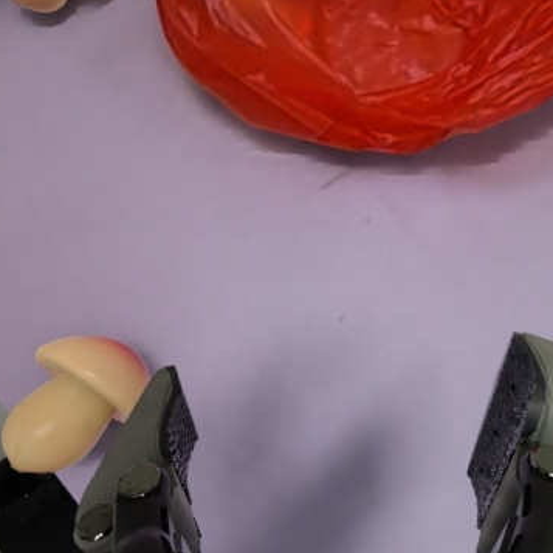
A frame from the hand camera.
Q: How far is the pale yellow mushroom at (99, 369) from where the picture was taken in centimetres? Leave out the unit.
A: 21
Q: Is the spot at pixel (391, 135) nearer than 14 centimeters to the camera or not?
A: No
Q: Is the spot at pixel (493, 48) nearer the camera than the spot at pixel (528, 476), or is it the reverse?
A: spot at pixel (528, 476)
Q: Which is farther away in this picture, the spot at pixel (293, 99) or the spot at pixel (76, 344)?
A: spot at pixel (293, 99)
